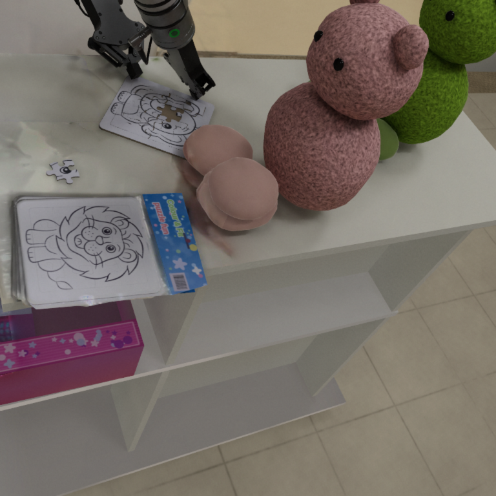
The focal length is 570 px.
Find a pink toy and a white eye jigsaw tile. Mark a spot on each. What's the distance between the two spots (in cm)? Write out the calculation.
Pink toy: pixel (336, 106), depth ≈ 64.1 cm
White eye jigsaw tile: pixel (59, 170), depth ≈ 69.5 cm
Gap across the image ≈ 33.5 cm
Depth gap = 69.5 - 64.1 = 5.4 cm
Total distance = √(gap across the image² + depth gap²) = √(33.5² + 5.4²) = 33.9 cm
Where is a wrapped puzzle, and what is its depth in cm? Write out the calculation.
Location: (104, 259)
Edge pixels: (22, 256), (194, 237)
Apparent size = √((194 - 22)² + (256 - 237)²) = 173 px
Real size ≈ 19.2 cm
Distance from the camera = focal length · real size / apparent size = 570 · 19.2 / 173 = 63.3 cm
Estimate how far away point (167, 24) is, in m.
0.667
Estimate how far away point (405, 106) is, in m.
0.857
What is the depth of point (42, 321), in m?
1.000
